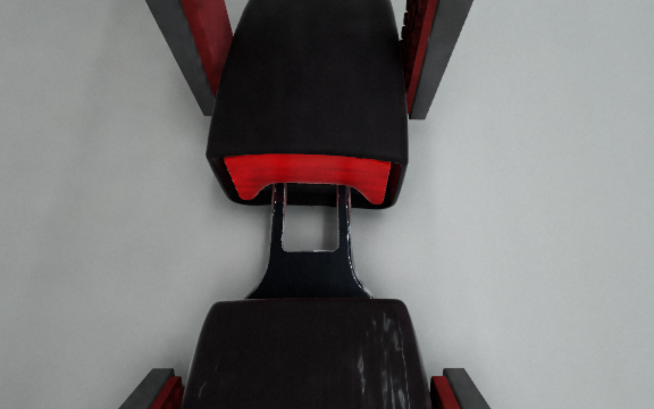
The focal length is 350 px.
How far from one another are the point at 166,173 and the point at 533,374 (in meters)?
0.126

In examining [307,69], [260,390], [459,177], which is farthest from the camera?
[459,177]

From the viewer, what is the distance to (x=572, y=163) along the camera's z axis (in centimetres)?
11.7

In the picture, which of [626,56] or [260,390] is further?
[626,56]

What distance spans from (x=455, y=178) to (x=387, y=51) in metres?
0.047

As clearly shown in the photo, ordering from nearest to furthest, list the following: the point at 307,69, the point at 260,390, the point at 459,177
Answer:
the point at 260,390
the point at 307,69
the point at 459,177

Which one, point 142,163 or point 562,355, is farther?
point 142,163

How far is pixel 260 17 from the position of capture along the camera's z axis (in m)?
0.103

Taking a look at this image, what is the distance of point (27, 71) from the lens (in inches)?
5.31

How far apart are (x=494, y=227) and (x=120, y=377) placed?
0.116 meters

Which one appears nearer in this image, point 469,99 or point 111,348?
point 111,348

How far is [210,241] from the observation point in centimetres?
10.9

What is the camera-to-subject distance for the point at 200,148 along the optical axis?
0.397 feet

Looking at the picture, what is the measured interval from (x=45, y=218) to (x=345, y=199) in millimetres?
96

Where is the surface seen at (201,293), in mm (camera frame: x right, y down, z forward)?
(-37, 26, 103)

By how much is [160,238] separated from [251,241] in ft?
0.093

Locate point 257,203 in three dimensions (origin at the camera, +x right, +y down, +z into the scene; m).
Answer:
(-0.021, 0.000, 0.106)

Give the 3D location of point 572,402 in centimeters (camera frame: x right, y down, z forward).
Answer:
(6.5, 5.2, 9.1)

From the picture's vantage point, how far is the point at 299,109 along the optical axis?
0.085m

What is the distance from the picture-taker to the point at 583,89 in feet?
0.418

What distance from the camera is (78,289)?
104 mm

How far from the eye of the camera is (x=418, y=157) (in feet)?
0.388

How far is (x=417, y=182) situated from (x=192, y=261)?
75 millimetres
